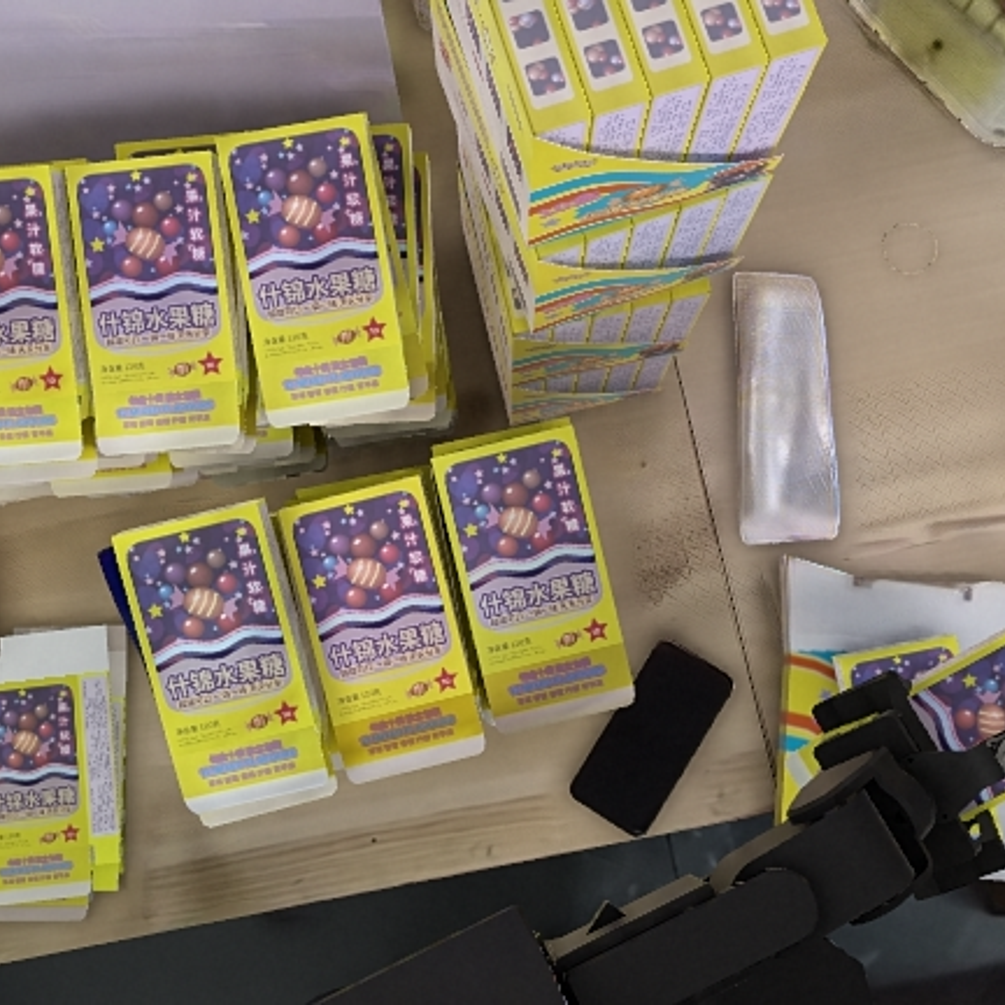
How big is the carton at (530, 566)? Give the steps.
Actual size: about 19.1 cm
Opposite edges: (501, 442), (567, 718)
Apparent size = sqrt((567 - 501)^2 + (718 - 442)^2) = 284 px
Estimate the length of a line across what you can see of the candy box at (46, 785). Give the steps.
Actual size: about 23.4 cm
Opposite edges: (38, 632), (53, 899)
Apparent size = sqrt((53 - 38)^2 + (899 - 632)^2) = 267 px
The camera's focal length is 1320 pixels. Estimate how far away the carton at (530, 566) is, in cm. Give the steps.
Depth = focal length * actual size / apparent size = 1320 * 19.1 / 284 = 88.8 cm
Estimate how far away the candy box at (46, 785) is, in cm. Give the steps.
Depth = focal length * actual size / apparent size = 1320 * 23.4 / 267 = 115.7 cm
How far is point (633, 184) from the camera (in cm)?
70.7
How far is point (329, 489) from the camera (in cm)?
93.8
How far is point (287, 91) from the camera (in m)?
0.99
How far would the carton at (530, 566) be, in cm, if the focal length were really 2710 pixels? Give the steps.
Depth = focal length * actual size / apparent size = 2710 * 19.1 / 284 = 182.3 cm
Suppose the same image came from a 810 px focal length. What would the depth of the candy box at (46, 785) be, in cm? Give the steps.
Depth = focal length * actual size / apparent size = 810 * 23.4 / 267 = 71.0 cm
